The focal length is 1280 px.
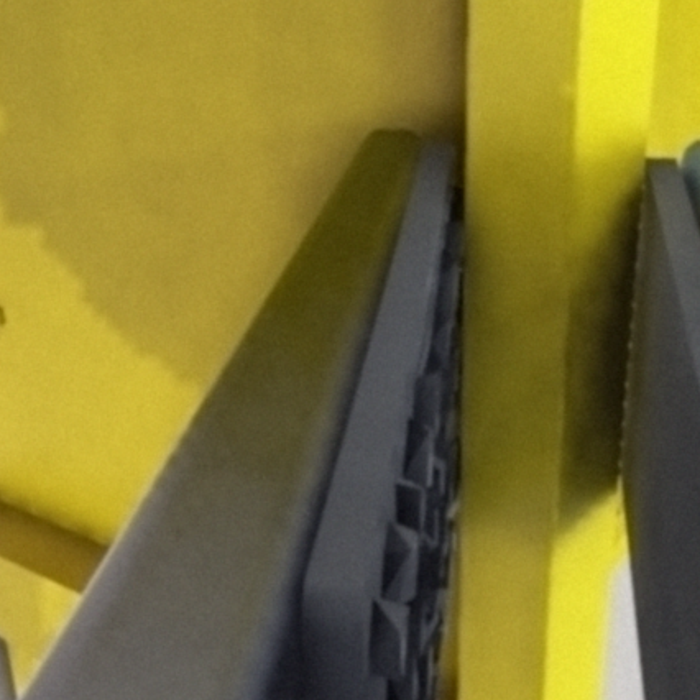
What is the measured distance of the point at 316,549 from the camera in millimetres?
43

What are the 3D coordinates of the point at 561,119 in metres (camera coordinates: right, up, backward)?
(0.012, 0.013, -0.070)

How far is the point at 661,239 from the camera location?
0.071 metres

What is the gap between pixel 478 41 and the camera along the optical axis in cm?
7.2

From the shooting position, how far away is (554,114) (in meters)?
0.070

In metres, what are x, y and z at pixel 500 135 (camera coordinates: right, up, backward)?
(0.009, 0.012, -0.073)

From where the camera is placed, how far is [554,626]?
0.283 feet

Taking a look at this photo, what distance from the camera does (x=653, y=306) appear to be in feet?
0.243

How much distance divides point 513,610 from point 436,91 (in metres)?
0.036

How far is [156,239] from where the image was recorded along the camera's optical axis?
0.108m

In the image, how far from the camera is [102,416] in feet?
0.400

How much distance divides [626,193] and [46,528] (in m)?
0.078

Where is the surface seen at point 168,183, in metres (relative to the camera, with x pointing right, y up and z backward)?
(-0.014, 0.013, -0.104)

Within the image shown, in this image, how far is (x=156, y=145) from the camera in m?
0.104
